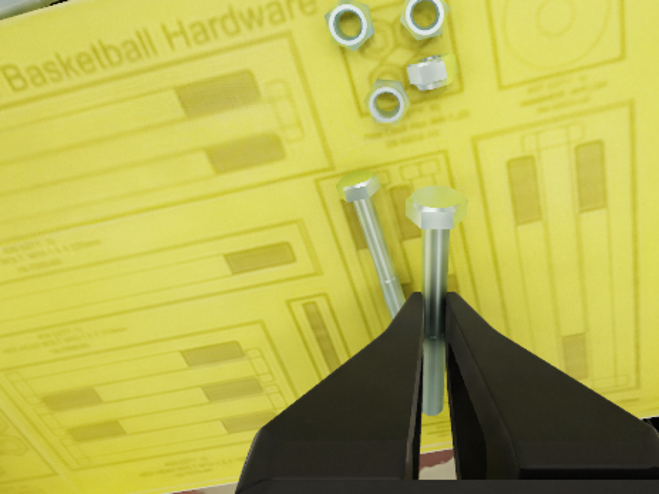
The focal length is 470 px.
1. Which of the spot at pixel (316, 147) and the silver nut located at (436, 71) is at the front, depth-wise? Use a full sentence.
Of the silver nut located at (436, 71) and the spot at pixel (316, 147), the one nearer the lens is the silver nut located at (436, 71).
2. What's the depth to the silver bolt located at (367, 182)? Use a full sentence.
The distance between the lens and the silver bolt located at (367, 182) is 15.5 centimeters.
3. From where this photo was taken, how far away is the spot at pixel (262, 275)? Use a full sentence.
The spot at pixel (262, 275) sits 19.4 centimeters from the camera.
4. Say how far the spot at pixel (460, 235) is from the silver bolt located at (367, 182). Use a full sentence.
The 3D distance between the spot at pixel (460, 235) and the silver bolt located at (367, 182) comes to 4.3 centimeters.
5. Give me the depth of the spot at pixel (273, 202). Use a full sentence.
The spot at pixel (273, 202) has a depth from the camera of 17.7 centimeters.
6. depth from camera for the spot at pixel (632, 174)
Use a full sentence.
From the lens, the spot at pixel (632, 174) is about 14.8 centimeters away.
